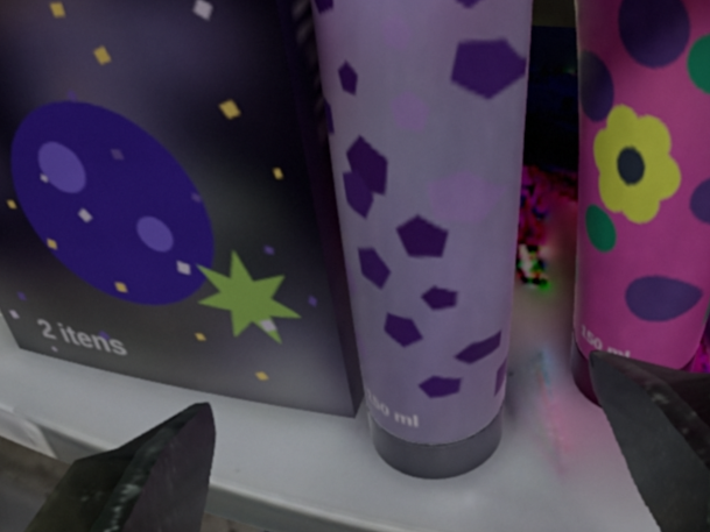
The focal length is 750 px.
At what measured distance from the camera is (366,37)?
17.1cm

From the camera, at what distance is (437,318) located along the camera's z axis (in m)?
0.205

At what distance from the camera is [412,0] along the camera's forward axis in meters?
0.158

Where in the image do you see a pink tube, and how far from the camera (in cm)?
(691, 77), 18.1 cm

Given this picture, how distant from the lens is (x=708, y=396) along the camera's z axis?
0.096 meters

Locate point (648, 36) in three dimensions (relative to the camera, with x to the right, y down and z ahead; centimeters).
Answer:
(8.0, -6.0, 18.6)

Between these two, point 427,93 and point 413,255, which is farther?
point 413,255

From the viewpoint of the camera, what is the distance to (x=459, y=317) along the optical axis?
204 millimetres

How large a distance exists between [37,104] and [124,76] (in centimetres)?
4.0

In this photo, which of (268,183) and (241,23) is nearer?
(241,23)

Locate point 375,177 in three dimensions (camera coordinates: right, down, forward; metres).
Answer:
(0.005, -0.022, 0.189)

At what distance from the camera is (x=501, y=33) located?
6.04 inches

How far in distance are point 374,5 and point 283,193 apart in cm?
7.2

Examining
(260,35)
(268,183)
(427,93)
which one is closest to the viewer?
(427,93)

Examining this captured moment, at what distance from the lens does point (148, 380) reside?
0.308 meters

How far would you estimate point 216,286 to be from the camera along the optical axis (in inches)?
10.11

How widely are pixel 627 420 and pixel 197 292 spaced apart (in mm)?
179

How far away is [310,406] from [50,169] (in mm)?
129
